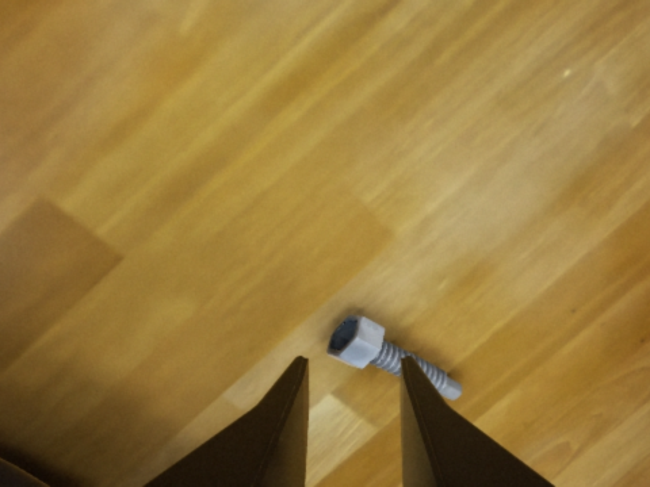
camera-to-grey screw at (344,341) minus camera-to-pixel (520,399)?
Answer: My estimate is -3.5 cm.
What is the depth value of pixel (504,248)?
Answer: About 22.3 cm from the camera.
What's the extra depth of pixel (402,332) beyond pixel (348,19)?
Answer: About 4.8 cm further away.
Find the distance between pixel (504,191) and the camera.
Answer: The camera is 21.4 cm from pixel (504,191).
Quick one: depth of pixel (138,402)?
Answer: 21.7 cm or so.
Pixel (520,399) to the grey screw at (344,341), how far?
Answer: It comes to 7.9 cm.
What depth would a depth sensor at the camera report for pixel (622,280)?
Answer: Around 24.1 cm.
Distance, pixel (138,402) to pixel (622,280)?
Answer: Looks like 16.7 cm.
